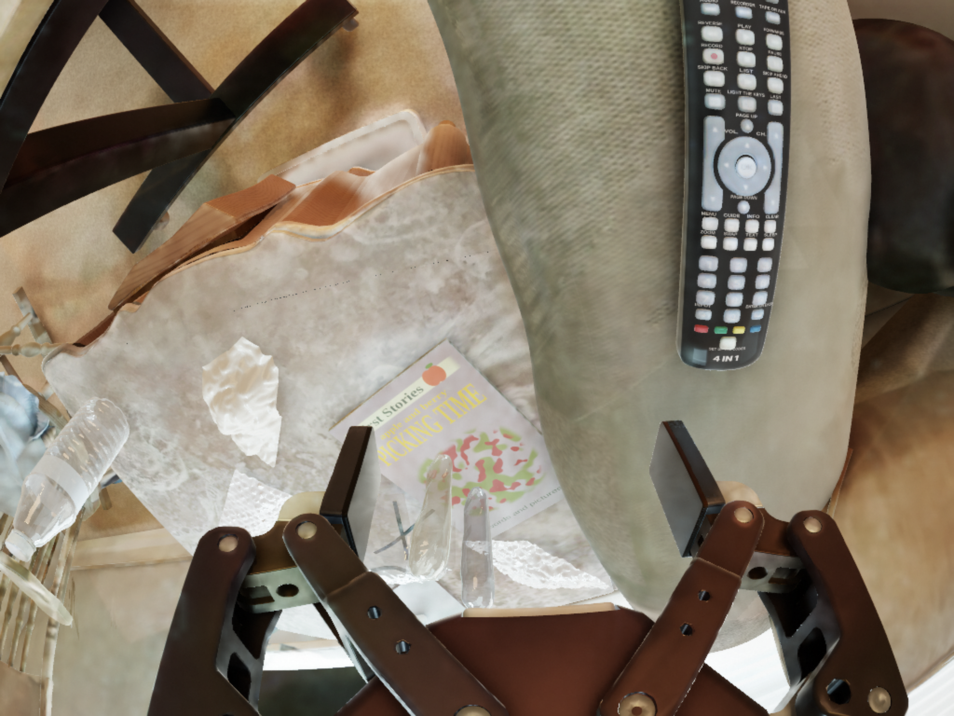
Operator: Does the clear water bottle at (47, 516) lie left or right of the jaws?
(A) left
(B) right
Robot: (A) left
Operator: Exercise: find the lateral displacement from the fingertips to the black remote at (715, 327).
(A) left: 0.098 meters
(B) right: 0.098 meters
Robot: (B) right: 0.098 meters
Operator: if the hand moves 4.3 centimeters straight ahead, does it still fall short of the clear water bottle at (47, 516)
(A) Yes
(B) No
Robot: (A) Yes
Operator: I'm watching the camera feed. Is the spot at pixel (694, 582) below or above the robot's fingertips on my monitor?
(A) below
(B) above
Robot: (A) below
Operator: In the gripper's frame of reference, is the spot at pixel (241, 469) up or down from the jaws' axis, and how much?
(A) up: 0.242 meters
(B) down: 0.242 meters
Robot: (B) down: 0.242 meters
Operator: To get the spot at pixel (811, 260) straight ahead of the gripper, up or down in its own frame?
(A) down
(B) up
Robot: (B) up
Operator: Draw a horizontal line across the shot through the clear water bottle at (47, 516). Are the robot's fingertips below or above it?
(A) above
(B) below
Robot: (A) above
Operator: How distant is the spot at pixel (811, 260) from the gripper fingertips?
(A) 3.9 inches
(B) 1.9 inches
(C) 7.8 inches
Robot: (C) 7.8 inches
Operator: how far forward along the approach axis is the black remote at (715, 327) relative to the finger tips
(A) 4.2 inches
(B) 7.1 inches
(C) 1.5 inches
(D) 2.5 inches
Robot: (D) 2.5 inches
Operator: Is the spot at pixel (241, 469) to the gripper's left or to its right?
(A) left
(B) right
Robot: (A) left
